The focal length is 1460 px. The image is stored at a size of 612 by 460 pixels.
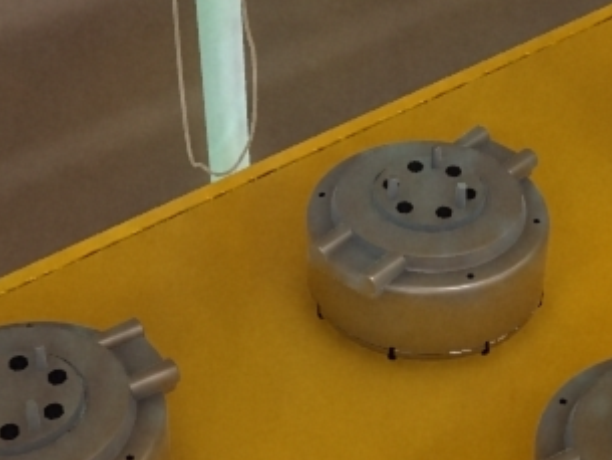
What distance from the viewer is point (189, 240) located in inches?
24.10

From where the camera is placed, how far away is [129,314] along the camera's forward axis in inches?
22.76

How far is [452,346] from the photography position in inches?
21.56

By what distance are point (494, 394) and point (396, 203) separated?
3.14 inches

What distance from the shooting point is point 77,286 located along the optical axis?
59.1cm

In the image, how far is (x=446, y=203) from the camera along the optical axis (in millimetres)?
553

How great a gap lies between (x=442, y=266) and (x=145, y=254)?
0.135 meters

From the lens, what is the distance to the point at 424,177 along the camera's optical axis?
0.566 meters

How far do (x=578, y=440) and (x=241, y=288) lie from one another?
17.3 cm

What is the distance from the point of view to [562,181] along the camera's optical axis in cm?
63.9

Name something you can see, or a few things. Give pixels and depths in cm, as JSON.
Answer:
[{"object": "motor", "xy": [444, 284], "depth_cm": 53.2}]

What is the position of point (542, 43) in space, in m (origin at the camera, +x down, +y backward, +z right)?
(-0.094, -0.728, 0.119)

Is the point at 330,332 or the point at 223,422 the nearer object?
the point at 223,422

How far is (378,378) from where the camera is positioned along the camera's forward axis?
1.800 ft

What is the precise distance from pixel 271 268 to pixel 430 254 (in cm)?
8.6

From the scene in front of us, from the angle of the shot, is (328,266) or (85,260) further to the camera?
(85,260)

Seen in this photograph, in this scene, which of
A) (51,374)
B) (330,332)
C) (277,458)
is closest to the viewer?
(51,374)

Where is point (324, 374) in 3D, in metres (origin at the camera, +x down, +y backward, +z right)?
(0.054, -0.551, 0.007)
